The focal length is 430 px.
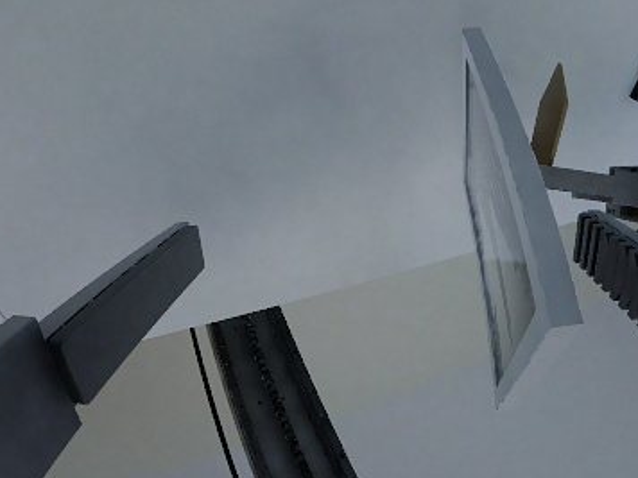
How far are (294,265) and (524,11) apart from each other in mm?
327

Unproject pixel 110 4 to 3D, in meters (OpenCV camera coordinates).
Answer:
(-0.127, -0.139, 0.207)

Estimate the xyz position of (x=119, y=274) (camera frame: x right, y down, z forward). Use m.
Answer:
(-0.037, 0.006, 0.073)

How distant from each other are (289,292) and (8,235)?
284 millimetres

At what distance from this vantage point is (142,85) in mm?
251

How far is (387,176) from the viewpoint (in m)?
0.389

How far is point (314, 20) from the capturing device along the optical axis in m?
0.264

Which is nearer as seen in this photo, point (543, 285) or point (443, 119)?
point (543, 285)

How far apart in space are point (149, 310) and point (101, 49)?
0.726ft

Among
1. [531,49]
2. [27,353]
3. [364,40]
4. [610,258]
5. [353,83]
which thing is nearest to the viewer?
[27,353]

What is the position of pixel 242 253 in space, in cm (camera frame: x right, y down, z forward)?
(-7.0, 1.3, 38.7)

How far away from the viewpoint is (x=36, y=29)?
0.196 m

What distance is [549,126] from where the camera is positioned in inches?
8.84

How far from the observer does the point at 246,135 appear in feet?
1.008

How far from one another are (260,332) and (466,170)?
21.68 inches

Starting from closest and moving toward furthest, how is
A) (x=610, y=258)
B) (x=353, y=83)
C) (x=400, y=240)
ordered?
(x=610, y=258) < (x=353, y=83) < (x=400, y=240)

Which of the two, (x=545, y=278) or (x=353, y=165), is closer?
(x=545, y=278)

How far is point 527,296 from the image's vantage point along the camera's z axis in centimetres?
16.3

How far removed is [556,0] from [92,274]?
483 millimetres

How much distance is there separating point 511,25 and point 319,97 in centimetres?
18.5

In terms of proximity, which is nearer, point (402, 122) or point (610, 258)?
point (610, 258)

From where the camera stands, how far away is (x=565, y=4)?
313mm

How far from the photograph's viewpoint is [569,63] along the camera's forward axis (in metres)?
0.367
